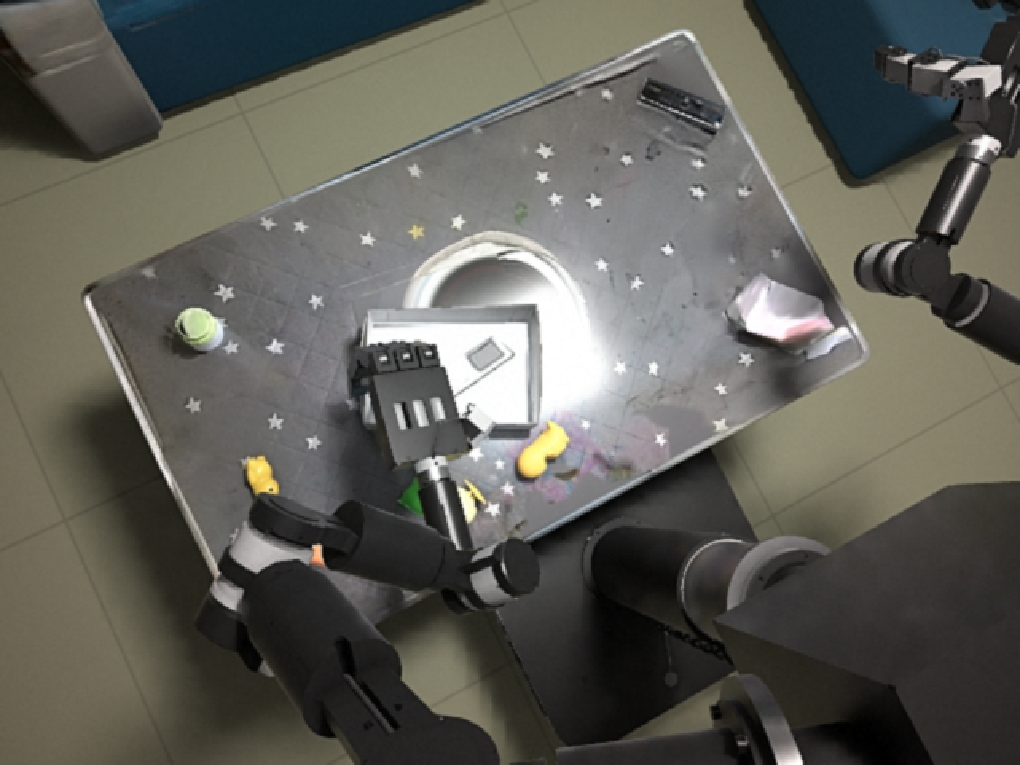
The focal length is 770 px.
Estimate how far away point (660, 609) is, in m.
1.162
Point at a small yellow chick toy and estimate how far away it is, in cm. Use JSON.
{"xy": [266, 485], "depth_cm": 117.1}
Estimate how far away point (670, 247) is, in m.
1.356
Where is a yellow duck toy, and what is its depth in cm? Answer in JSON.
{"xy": [555, 437], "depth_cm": 123.1}
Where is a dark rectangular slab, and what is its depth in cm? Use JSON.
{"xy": [652, 88], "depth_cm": 138.4}
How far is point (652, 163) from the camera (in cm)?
137.8
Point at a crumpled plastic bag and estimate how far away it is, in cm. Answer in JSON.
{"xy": [786, 308], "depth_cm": 128.6}
